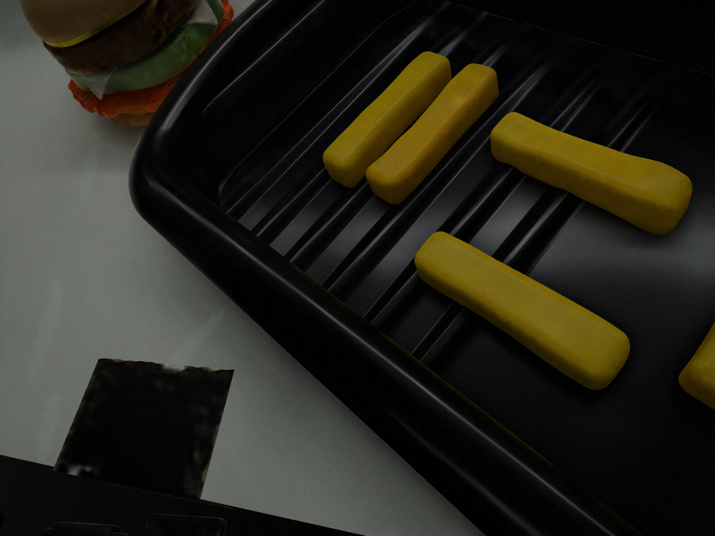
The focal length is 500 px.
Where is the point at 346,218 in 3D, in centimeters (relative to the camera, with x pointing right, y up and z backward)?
(-0.3, 1.5, -15.5)

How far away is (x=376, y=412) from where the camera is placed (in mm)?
96

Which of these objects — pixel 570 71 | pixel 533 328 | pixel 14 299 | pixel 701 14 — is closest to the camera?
pixel 533 328

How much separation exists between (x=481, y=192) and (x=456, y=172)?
1.2 centimetres

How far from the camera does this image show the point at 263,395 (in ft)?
0.452

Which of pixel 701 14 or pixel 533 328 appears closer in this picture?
pixel 533 328

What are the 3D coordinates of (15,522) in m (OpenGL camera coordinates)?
(-0.687, -0.512, -1.010)

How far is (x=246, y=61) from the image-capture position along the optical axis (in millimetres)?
174

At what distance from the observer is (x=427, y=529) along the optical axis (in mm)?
111

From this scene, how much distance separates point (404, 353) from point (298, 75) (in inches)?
4.95

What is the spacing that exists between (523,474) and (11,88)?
31.0cm

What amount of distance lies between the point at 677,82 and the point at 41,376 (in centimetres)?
21.6

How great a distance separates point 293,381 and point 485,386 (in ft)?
0.168

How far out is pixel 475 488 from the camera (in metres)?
0.084

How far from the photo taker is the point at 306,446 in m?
0.127

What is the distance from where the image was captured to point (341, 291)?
0.143 meters

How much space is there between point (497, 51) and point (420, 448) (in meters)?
0.138

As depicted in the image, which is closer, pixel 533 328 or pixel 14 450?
pixel 533 328

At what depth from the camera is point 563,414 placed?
112mm

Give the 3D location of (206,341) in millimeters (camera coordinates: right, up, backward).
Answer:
(-46, -22, -152)

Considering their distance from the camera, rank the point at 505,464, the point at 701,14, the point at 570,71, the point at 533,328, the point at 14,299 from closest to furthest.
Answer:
1. the point at 505,464
2. the point at 533,328
3. the point at 701,14
4. the point at 570,71
5. the point at 14,299

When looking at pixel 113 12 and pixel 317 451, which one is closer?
pixel 317 451

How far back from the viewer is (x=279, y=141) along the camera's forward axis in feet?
0.598
